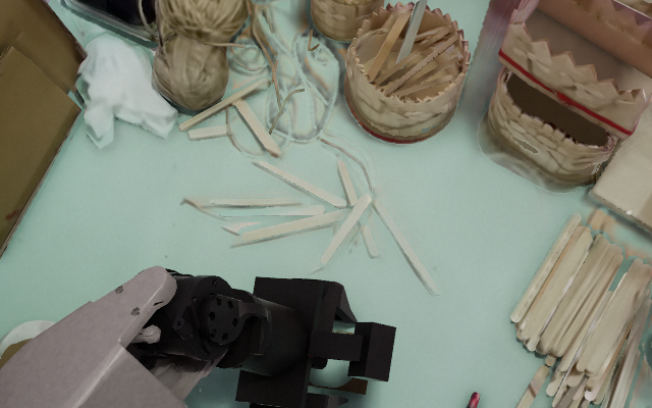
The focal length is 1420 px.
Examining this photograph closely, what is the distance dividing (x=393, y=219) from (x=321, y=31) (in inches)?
7.30

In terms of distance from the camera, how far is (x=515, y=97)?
4.134ft

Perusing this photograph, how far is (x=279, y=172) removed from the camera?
1.256m

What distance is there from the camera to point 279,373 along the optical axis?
1118 mm

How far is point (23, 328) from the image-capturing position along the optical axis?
1.230m

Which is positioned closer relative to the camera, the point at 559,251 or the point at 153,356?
the point at 153,356

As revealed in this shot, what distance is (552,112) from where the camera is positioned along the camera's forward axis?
125.6cm

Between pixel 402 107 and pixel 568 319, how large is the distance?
0.755 feet

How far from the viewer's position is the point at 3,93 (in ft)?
3.831

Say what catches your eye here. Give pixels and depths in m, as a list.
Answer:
- brown cardboard cutout (359, 384): 1.210 m
- craft stick (349, 189): 1.249 m
- white tissue (111, 72): 1.269 m
- beige twine ball (203, 60): 1.223 m

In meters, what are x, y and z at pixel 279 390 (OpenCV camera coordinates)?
(-0.037, 0.147, 1.121)

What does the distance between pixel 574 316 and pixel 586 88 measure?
8.59 inches

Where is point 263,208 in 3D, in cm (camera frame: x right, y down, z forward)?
(-5.5, 0.4, 124.9)

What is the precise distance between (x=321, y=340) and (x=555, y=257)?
0.818 ft

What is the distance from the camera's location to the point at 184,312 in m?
0.998

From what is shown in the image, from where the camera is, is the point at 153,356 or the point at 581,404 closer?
the point at 153,356

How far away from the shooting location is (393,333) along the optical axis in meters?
1.082

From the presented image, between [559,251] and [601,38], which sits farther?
[559,251]
